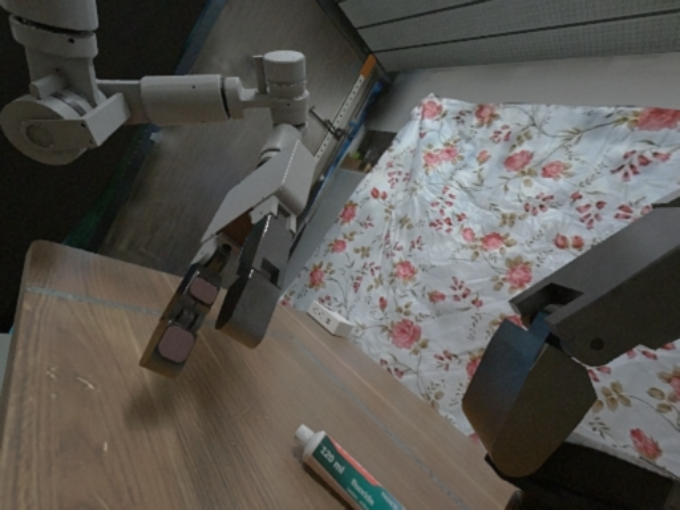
**please estimate depth for the white box at [324, 318]
Use meters.**
0.960 metres from the camera.

**The surface at [262, 344] or the surface at [477, 379]: which one is nearer the camera?**
Looks like the surface at [477, 379].

**Is the surface at [519, 98] at less than 4.1 metres from the camera? Write 1 for yes and 0 for no.**
1

